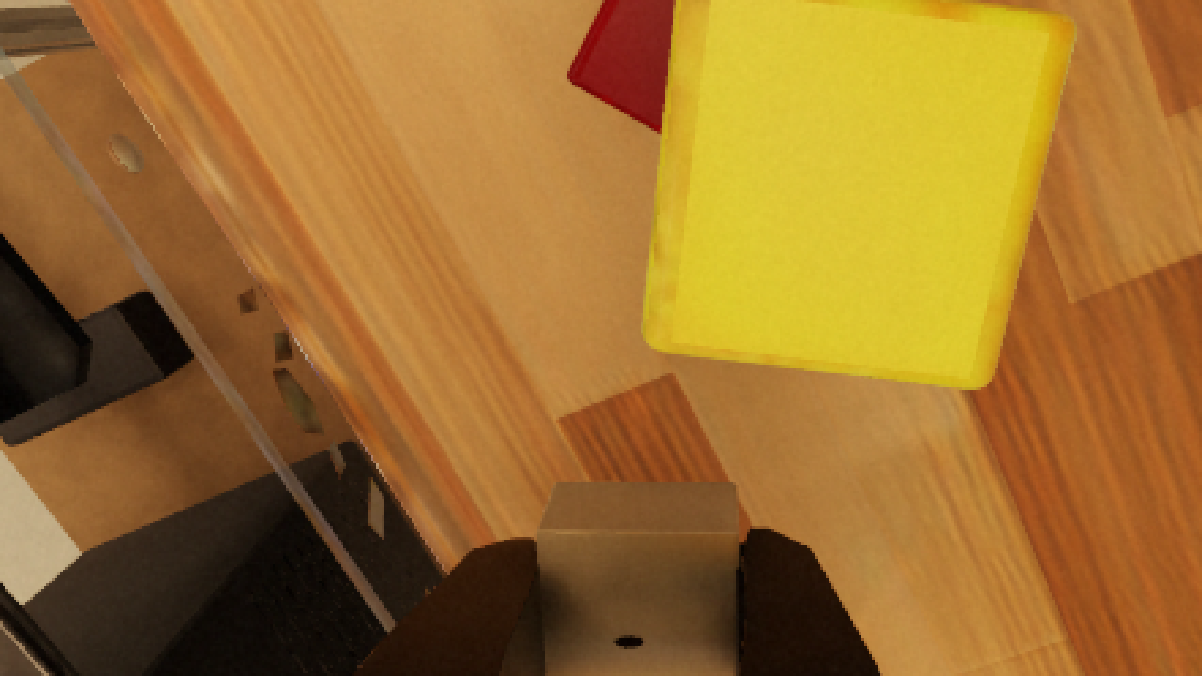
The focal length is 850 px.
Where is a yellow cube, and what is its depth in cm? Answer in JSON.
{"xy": [843, 156], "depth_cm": 6.1}
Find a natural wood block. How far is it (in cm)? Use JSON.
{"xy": [677, 606], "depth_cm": 12.6}
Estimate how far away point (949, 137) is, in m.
0.061
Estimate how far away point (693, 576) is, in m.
0.125
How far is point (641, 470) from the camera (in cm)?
20.5
